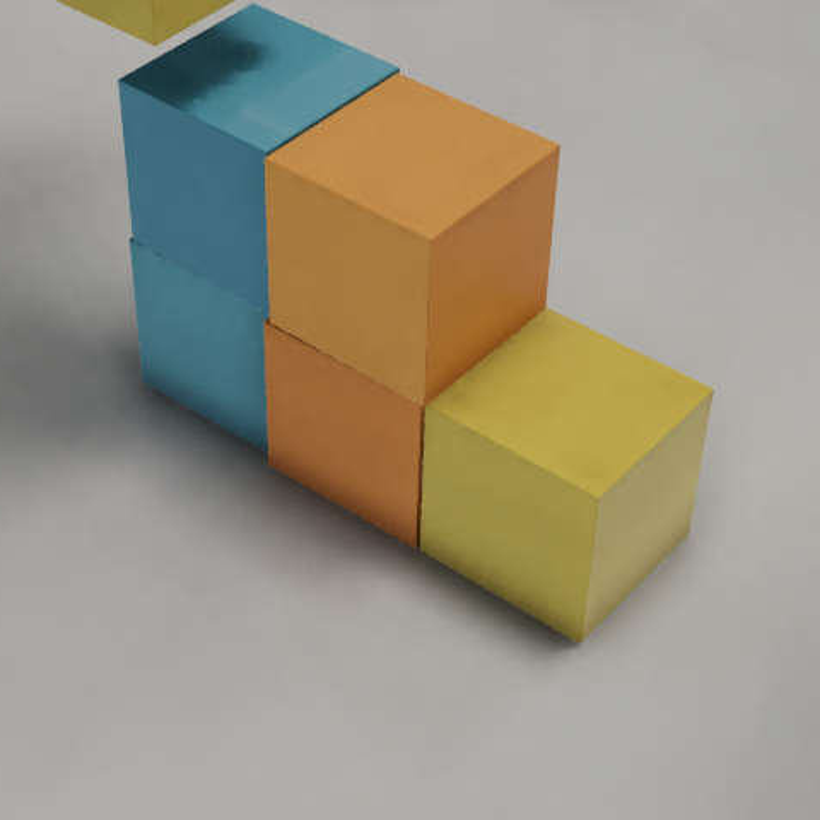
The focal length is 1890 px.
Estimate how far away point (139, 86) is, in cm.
37.3
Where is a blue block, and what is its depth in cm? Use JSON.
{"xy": [226, 376], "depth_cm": 40.6}
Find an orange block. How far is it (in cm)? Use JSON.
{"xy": [345, 439], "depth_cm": 38.5}
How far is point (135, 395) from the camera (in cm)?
42.6
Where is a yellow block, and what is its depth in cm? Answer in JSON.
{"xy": [576, 441], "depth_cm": 35.5}
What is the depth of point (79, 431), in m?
0.417
